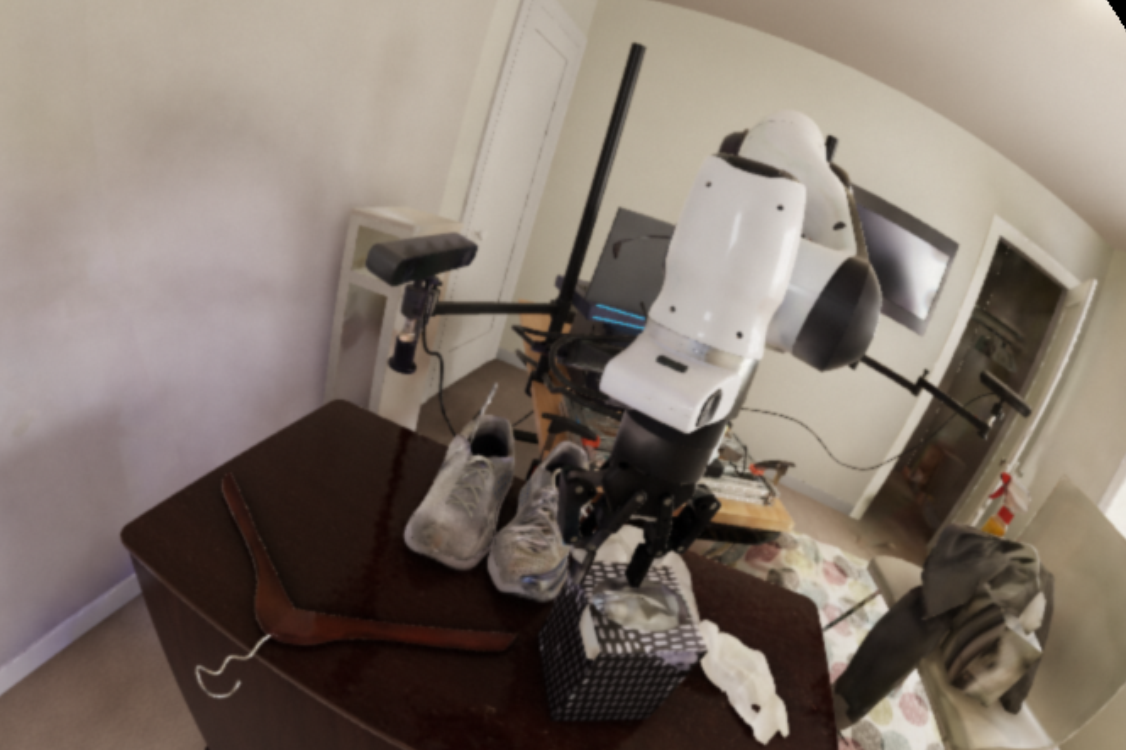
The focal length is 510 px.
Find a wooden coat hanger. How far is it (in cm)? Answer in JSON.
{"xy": [317, 628], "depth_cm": 45.8}
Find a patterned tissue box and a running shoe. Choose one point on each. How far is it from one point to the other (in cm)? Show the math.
Patterned tissue box: pixel (617, 630), depth ≈ 40.8 cm
Running shoe: pixel (468, 518), depth ≈ 62.2 cm
Offset across the image ≈ 15.3 cm
Depth offset = 62.2 − 40.8 = 21.4 cm
Straight-line distance = √(offset across the image² + depth offset²) = √(15.3² + 21.4²) = 26.3 cm
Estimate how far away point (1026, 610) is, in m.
0.403
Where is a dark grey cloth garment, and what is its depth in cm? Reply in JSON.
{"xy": [977, 571], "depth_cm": 49.5}
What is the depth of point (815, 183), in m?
0.413
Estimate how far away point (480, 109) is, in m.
1.821
